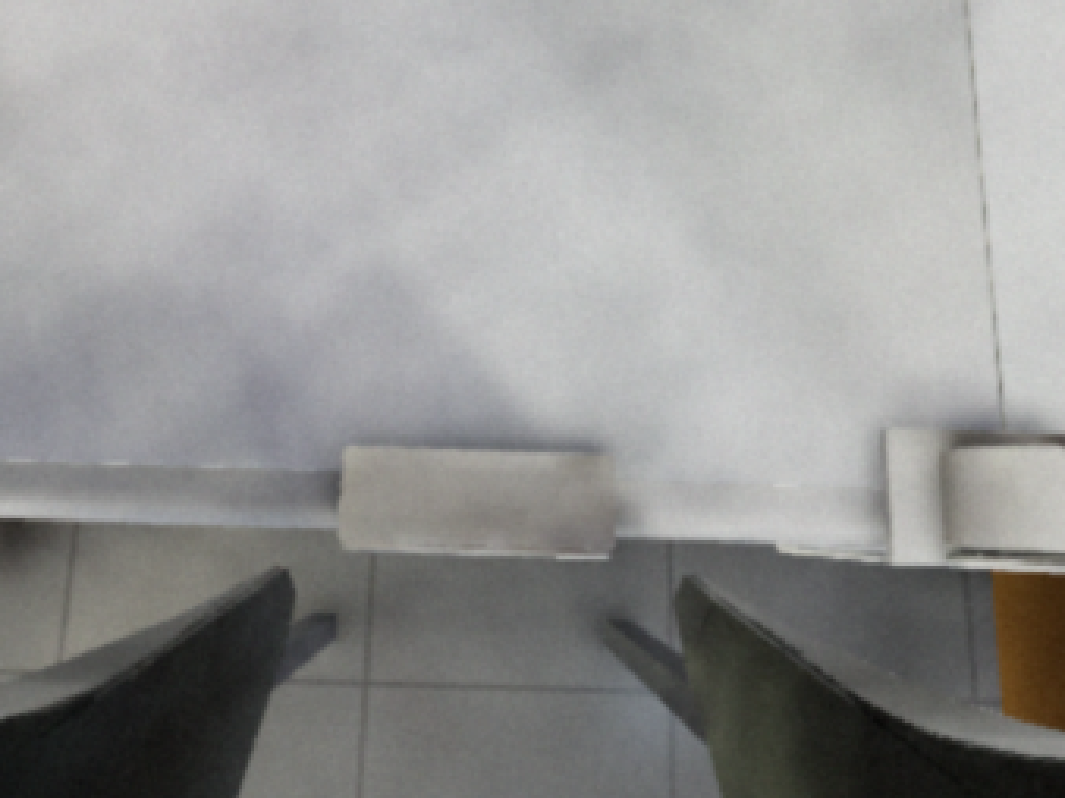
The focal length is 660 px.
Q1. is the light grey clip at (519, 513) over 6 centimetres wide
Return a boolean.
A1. False

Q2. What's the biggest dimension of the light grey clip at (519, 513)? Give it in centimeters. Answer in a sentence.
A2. The longest measurement of the light grey clip at (519, 513) is around 6.0 centimetres.

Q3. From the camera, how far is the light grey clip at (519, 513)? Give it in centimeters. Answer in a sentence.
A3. Judging by eye, the light grey clip at (519, 513) is 14.4 centimetres from the camera.

